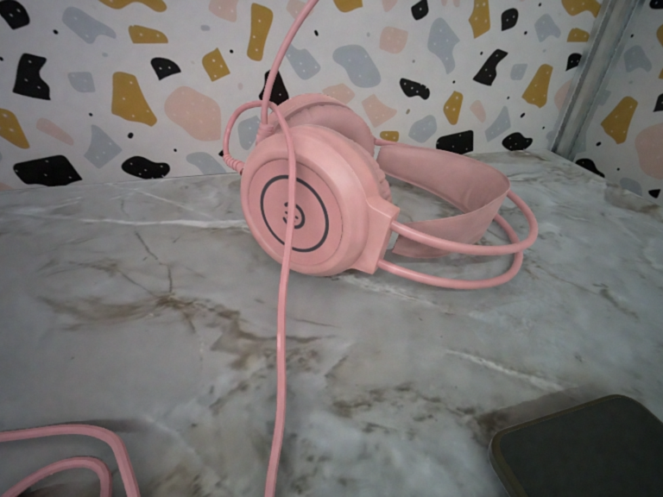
Q: How much distance separates the camera from the pink cable seen at (x=293, y=199) in mm?
A: 177 millimetres
Q: what is distance of the pink headphones seen at (x=341, y=232) to the camera
Give it in mm.
A: 199 millimetres
Q: The spot at (x=104, y=204) vs the spot at (x=426, y=248), which is nearer the lens?
A: the spot at (x=426, y=248)
